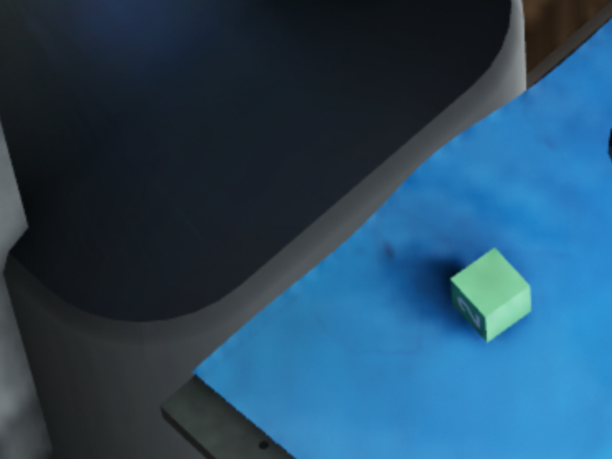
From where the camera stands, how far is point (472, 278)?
192.8cm

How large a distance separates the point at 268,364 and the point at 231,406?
0.096 ft

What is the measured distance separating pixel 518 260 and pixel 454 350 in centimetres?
6.2

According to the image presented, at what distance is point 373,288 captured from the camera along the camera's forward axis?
6.429 ft

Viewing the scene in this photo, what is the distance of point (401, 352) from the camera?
1.94 metres

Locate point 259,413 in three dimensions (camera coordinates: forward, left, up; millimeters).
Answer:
(1928, 23, -93)

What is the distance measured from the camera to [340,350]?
1943 millimetres

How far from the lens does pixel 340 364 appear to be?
1939 mm

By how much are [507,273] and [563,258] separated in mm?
45

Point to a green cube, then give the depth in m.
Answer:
[480, 301], 1.921 m

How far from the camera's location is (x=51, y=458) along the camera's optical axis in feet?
8.37

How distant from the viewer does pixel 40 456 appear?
2537 mm

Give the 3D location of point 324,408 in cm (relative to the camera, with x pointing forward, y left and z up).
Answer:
(192.7, -0.9, -9.0)

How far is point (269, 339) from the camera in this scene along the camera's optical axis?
1949 millimetres

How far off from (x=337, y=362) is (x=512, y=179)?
0.14m
